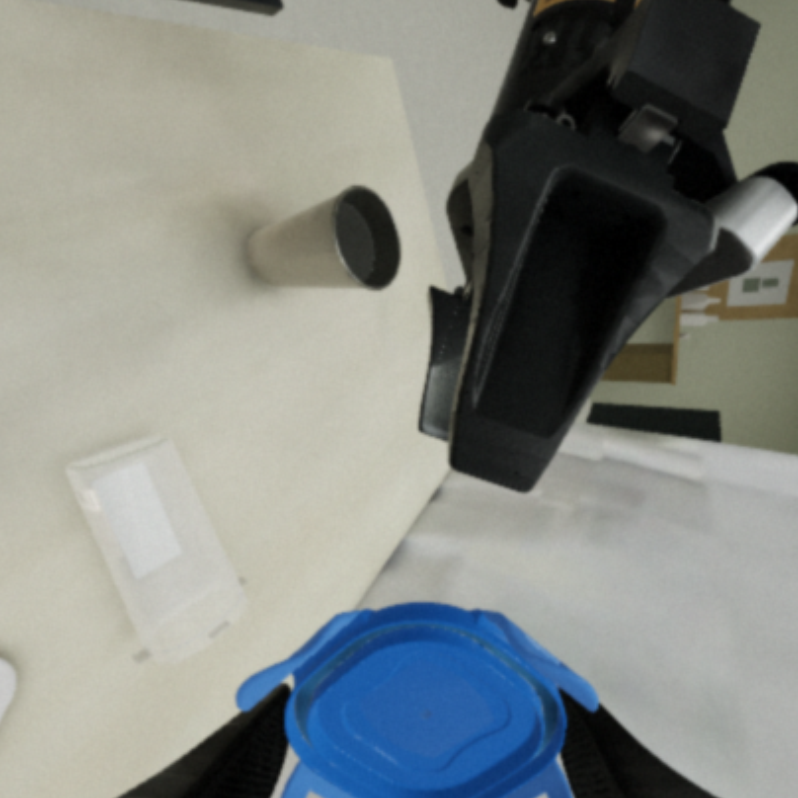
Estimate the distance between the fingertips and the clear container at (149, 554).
Approximately 26.8 centimetres
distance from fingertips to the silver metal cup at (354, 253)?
Approximately 36.5 centimetres
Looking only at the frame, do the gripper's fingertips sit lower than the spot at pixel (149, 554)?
Yes
